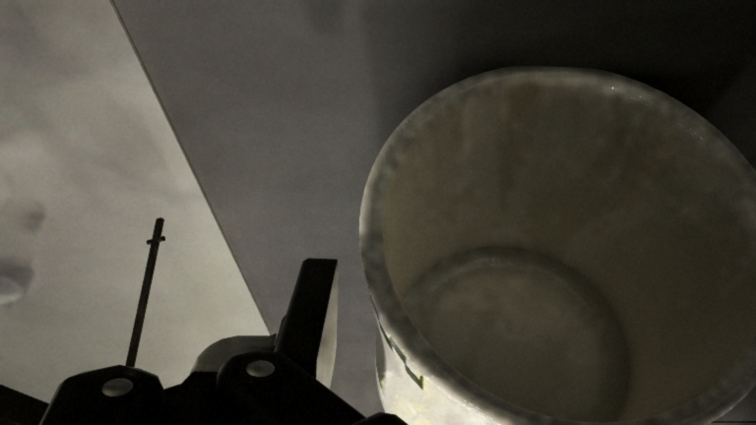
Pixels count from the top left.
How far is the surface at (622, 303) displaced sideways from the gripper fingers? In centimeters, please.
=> right 3.1 cm
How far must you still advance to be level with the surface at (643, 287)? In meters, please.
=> 0.034 m
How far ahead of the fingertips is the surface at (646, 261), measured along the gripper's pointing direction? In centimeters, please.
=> 3.2 cm
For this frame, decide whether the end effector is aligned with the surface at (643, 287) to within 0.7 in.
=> no
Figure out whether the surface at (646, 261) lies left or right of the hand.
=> right
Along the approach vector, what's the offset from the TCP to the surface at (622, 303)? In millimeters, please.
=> 44 mm
